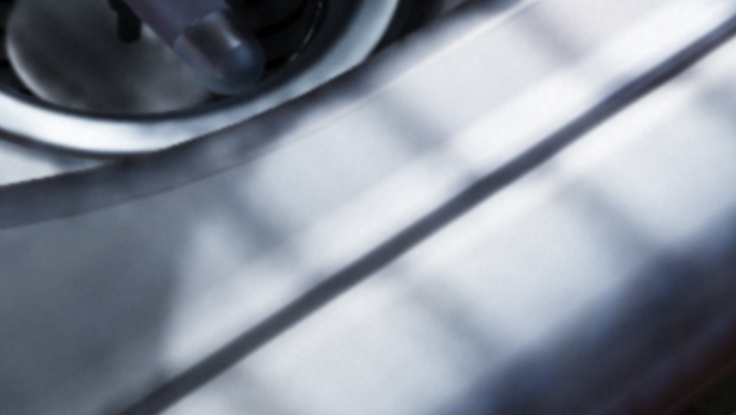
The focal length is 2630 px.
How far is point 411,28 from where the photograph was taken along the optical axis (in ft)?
1.667

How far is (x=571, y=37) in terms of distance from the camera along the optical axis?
24.1cm

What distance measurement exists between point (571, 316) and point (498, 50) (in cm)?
3.4

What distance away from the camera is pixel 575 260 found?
21.9cm

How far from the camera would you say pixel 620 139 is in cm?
22.8

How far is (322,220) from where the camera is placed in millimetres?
225

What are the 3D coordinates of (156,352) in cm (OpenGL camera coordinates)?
(-1.7, -1.2, -21.5)

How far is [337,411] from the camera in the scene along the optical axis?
0.207m

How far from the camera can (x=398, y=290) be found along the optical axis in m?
0.215

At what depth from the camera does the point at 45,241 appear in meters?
0.221

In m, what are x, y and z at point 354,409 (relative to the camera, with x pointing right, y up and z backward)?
(-0.001, -0.016, -0.207)

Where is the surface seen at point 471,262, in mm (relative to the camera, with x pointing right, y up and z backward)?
(9, -5, -218)

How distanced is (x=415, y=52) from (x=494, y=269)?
29 millimetres

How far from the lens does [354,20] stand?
0.509 m
